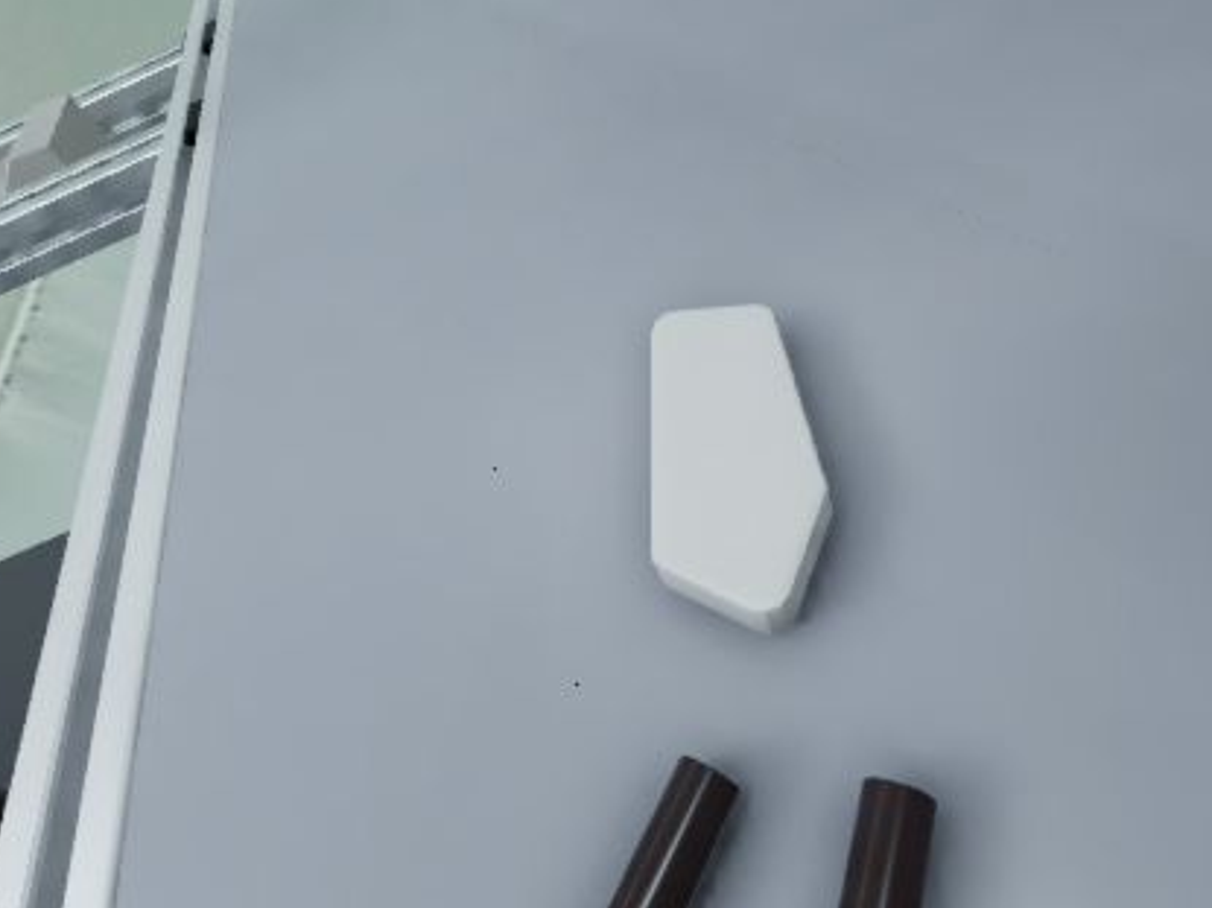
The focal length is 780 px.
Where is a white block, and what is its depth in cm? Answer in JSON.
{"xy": [722, 378], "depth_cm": 15.7}
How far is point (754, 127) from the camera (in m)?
0.223
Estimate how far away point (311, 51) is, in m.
0.357
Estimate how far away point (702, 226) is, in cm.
20.4
